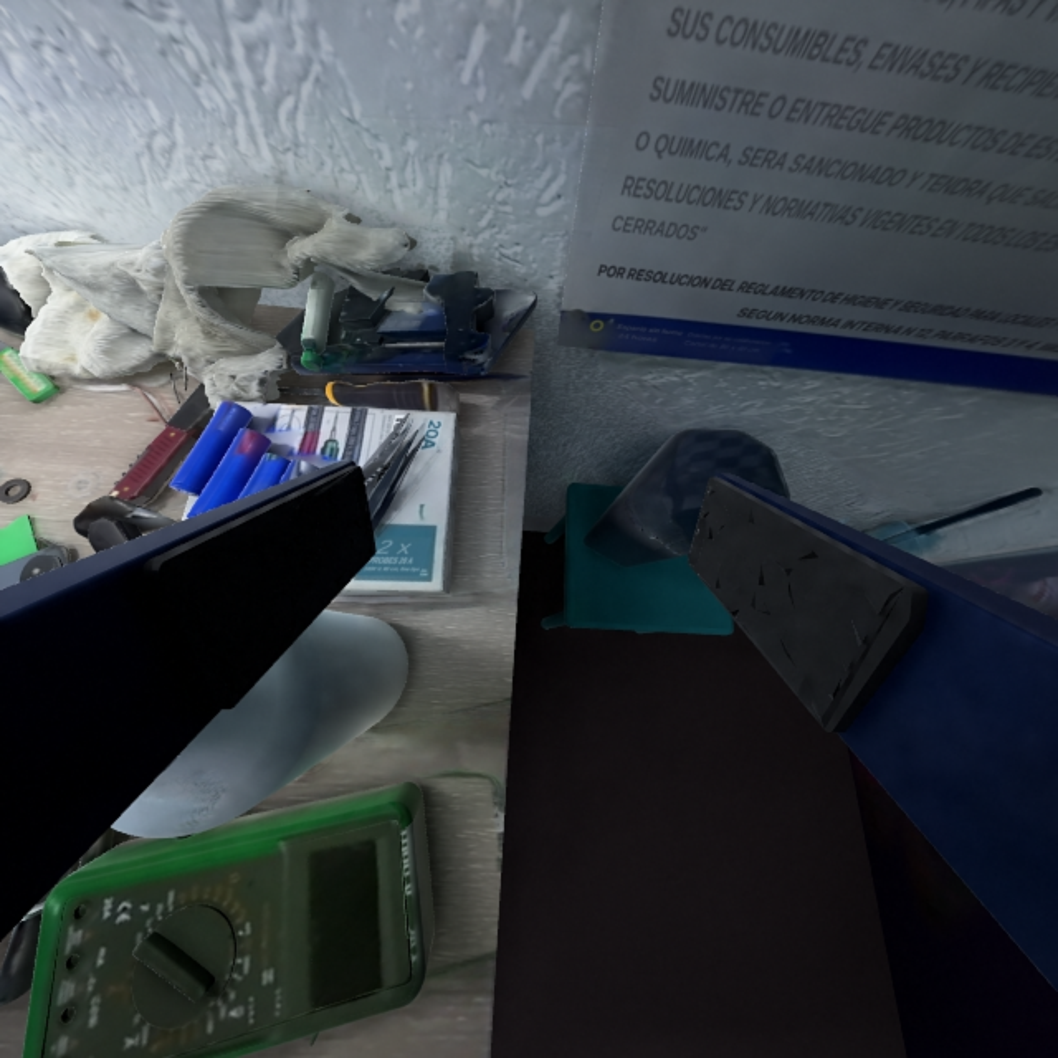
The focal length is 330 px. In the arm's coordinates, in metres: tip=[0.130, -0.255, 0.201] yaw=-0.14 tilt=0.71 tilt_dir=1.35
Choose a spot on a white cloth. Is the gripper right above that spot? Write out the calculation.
White cloth: pixel (116, 296)
Spot straight below the gripper: (515, 585)
Error right in the picture ≈ -0.289 m
Error up in the picture ≈ 0.185 m
Picture right, in the arm's axes = (cos(yaw), sin(yaw)) = (cos(-0.14), sin(-0.14)) = (0.990, -0.140)
Picture up, in the arm's axes = (-sin(yaw), cos(yaw)) = (0.140, 0.990)
Move = error right * picture right + error up * picture up = -0.289 * (0.990, -0.140) + 0.185 * (0.140, 0.990) = (-0.260, 0.224) m
Goal = tip + move = (0.130, -0.255) + (-0.260, 0.224) = (-0.130, -0.031) m
Length of the move = sqrt((-0.260)^2 + 0.224^2) = 0.343 m
Lined up (within 0.02 m)? 0.343 >= 0.02, so no
